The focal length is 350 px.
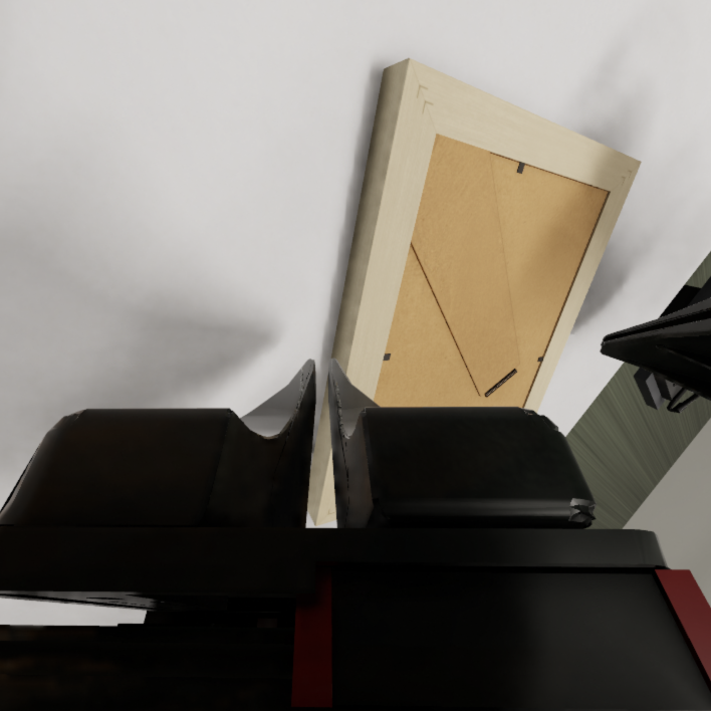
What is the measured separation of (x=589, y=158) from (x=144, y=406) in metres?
0.276

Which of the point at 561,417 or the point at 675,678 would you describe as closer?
the point at 675,678

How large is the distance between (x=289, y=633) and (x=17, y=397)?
156 mm

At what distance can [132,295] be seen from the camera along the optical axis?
12.8cm

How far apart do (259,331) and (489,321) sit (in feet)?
0.468

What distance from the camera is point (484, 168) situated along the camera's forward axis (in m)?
0.168

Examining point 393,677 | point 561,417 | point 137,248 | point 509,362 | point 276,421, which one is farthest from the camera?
point 561,417

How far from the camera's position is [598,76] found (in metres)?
0.205

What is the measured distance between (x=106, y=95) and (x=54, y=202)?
0.040 meters

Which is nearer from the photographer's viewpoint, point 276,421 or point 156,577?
point 156,577

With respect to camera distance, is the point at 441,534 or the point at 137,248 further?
the point at 137,248

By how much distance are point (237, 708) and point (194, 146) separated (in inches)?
5.80

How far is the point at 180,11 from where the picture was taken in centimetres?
9.7

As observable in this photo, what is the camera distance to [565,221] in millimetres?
221

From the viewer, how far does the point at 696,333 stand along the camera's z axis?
0.247 meters

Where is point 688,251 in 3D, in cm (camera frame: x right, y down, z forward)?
(32.3, -11.1, 36.8)

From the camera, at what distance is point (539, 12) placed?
0.166 meters

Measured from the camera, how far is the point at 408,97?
5.21 inches

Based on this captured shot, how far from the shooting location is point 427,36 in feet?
0.467

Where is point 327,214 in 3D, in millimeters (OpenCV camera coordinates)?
(-15, -69, 156)

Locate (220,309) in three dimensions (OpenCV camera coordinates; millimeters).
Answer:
(-63, -23, 150)

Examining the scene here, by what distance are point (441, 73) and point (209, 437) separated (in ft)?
0.553

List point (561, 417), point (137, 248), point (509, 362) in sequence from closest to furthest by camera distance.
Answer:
point (137, 248) → point (509, 362) → point (561, 417)
